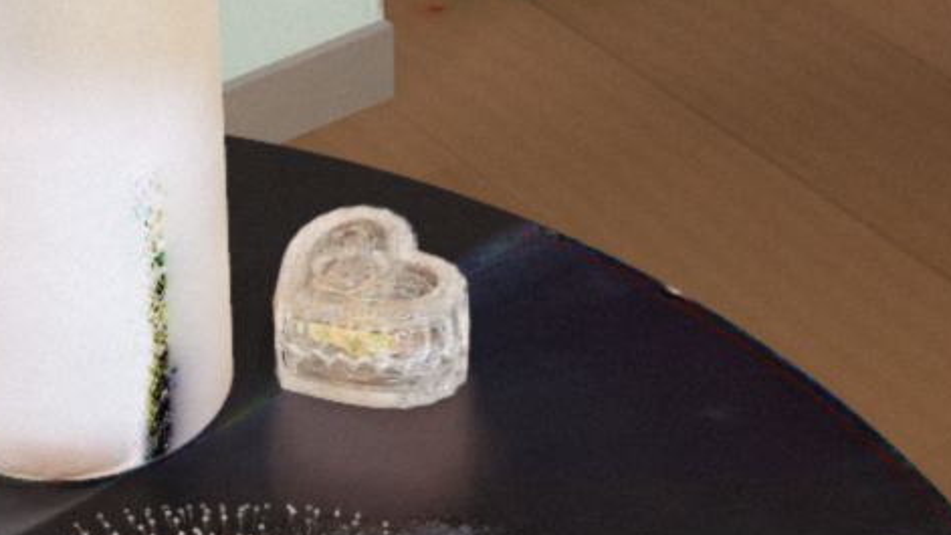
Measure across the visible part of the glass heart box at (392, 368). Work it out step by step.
Physical size ≈ 7.2 cm
Edge pixels: (277, 371), (468, 367)
Size in the image = √((468 − 277)² + (371 − 367)²) = 191 px
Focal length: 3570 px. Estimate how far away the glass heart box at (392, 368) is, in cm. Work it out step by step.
Distance = focal length × physical size ÷ size in the image = 3570 × 7.2 ÷ 191 = 134.6 cm
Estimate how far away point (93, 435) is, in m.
1.305
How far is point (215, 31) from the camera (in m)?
1.275
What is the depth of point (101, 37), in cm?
122.5
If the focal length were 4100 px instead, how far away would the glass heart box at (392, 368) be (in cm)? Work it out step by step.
Distance = focal length × physical size ÷ size in the image = 4100 × 7.2 ÷ 191 = 154.6 cm
